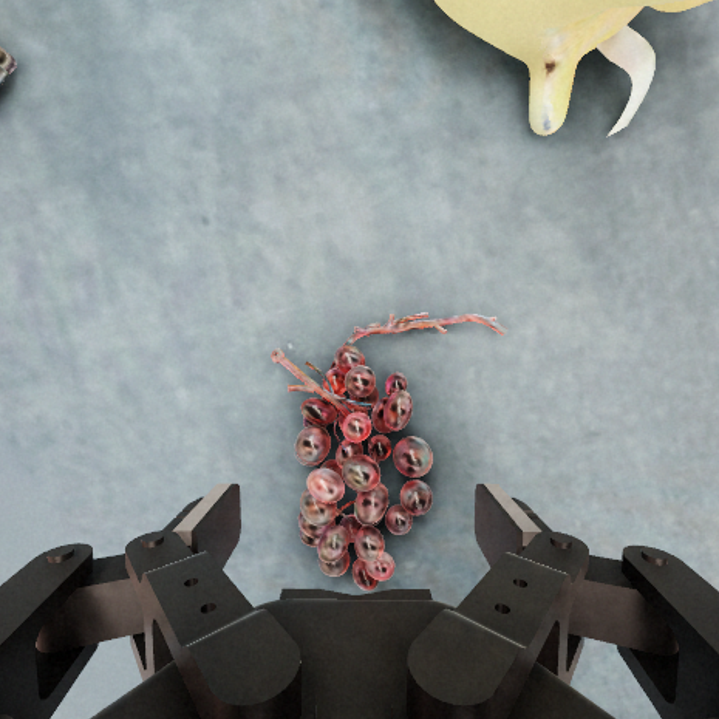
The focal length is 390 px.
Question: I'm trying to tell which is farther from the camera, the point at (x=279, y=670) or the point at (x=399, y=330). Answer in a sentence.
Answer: That would be the point at (x=399, y=330).

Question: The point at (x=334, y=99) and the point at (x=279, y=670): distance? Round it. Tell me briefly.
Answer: Straight line: 25 cm.

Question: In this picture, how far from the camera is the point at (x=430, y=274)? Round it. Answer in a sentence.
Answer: It's 22 cm away.

